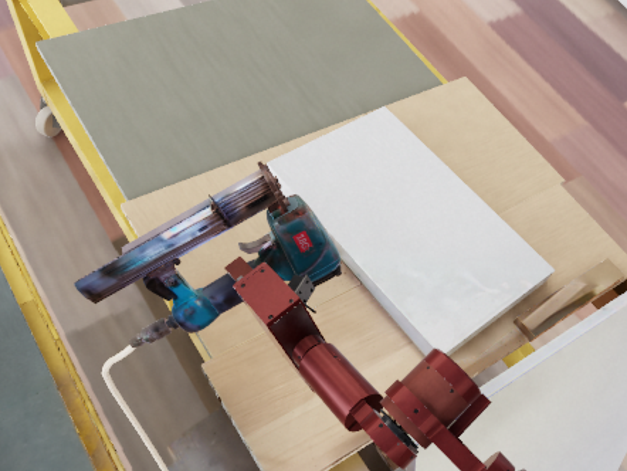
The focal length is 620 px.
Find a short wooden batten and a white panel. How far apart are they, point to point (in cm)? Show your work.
Short wooden batten: pixel (534, 317), depth ≈ 95.3 cm
White panel: pixel (448, 266), depth ≈ 95.3 cm
Offset in the image plane ≈ 15.3 cm
Depth offset = 95.3 − 95.3 = 0.0 cm
Total distance = √(offset in the image plane² + depth offset²) = √(15.3² + 0.0²) = 15.3 cm
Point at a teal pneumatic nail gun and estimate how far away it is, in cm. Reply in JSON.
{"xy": [143, 258], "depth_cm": 66.9}
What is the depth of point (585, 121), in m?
2.173
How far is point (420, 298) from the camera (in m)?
0.915
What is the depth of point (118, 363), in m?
1.470
